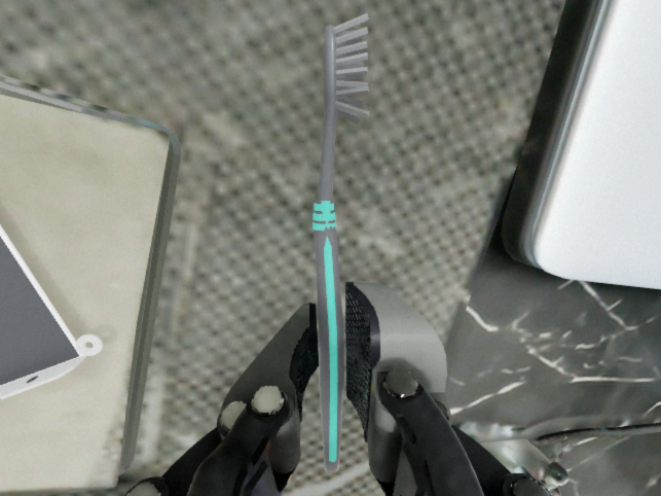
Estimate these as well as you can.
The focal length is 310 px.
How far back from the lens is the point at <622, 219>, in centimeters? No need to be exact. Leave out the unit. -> 12
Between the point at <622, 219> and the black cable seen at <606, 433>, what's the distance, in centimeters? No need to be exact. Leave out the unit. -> 14
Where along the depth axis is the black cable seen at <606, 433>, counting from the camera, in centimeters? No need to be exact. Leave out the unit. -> 17
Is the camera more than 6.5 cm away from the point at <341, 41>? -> Yes
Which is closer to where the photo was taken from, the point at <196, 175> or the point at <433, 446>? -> point at <433, 446>
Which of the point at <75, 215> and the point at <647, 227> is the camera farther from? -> point at <647, 227>
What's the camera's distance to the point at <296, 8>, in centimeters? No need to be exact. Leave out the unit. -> 11
